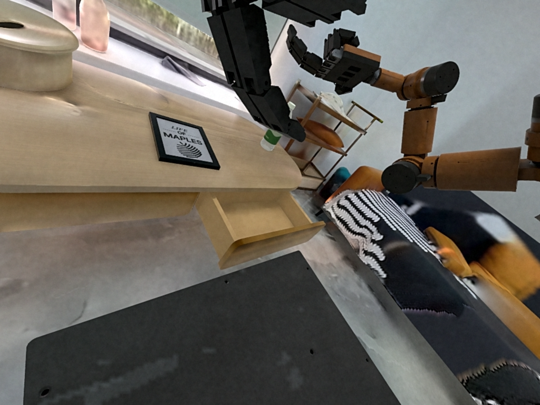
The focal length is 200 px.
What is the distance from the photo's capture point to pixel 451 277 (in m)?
1.180

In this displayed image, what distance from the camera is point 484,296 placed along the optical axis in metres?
1.131

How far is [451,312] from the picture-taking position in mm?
1028

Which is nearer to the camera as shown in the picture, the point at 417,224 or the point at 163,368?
the point at 163,368

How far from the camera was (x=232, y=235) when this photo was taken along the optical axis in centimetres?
48.0

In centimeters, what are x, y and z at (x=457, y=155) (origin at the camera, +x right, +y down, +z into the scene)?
(50.5, -12.6, 53.9)

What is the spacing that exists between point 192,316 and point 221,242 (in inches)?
7.65

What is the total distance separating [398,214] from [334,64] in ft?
4.469

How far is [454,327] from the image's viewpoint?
3.344ft

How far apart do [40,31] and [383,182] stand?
3.066 feet

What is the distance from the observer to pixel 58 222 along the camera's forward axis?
15.17 inches

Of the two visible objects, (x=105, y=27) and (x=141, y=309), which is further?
(x=105, y=27)

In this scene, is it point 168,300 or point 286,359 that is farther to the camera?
point 286,359

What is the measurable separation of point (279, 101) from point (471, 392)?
63.87 inches

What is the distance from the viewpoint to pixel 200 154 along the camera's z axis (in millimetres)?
559

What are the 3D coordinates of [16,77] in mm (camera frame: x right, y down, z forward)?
(-484, -239, 383)

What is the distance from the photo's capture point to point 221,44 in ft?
0.594

